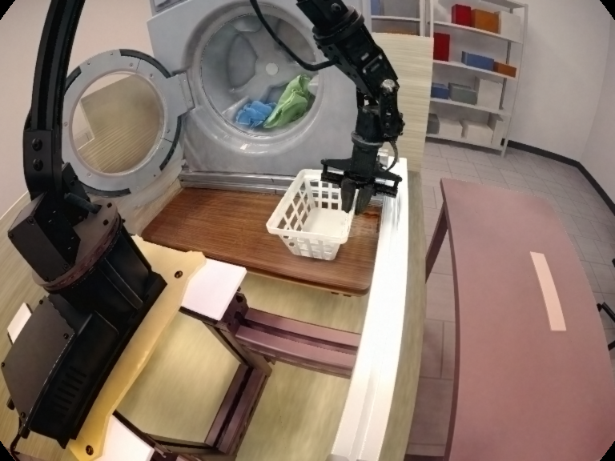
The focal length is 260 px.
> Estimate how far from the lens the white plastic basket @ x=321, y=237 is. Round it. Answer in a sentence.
It's about 29 centimetres away.
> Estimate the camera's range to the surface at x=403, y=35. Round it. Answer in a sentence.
I'd say 49 centimetres.
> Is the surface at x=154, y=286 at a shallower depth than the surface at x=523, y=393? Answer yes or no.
yes
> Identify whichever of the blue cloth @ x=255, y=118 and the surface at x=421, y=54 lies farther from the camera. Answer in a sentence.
The surface at x=421, y=54, it's more distant.
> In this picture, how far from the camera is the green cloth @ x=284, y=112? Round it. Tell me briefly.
Close to 44 centimetres.
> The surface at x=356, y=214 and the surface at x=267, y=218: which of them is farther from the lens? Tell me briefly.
the surface at x=267, y=218
